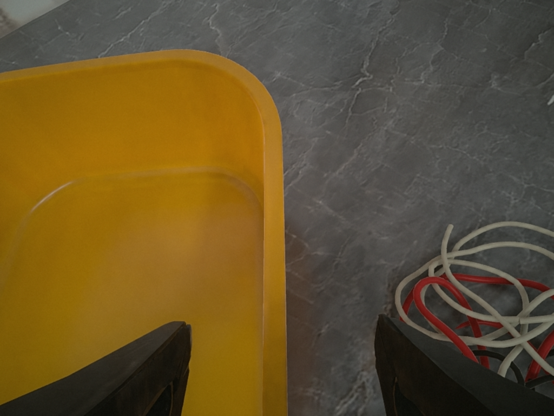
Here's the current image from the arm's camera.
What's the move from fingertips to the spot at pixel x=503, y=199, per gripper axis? Travel 102 millimetres to the right, 11 millimetres up and 90 millimetres forward.
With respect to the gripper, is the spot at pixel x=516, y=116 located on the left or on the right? Should be right.
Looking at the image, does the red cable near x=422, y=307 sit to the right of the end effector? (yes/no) Yes.
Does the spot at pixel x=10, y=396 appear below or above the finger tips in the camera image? In the camera image, the spot at pixel x=10, y=396 is below the finger tips.
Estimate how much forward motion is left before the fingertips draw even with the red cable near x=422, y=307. The red cable near x=422, y=307 is 47 millimetres ahead.
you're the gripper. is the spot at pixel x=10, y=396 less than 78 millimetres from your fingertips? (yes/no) No.
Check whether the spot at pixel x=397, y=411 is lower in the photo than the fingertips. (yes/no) Yes.
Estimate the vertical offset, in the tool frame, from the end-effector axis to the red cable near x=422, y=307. The up/down offset of the red cable near x=422, y=307 from the tool axis, in the end effector's frame, is 18 millimetres down.
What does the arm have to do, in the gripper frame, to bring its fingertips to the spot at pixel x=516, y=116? Using the gripper's own axes, the move from the fingertips to the spot at pixel x=516, y=116 is 121 millimetres to the right, 46 millimetres up and 120 millimetres forward.
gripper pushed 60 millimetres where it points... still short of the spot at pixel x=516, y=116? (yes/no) Yes.
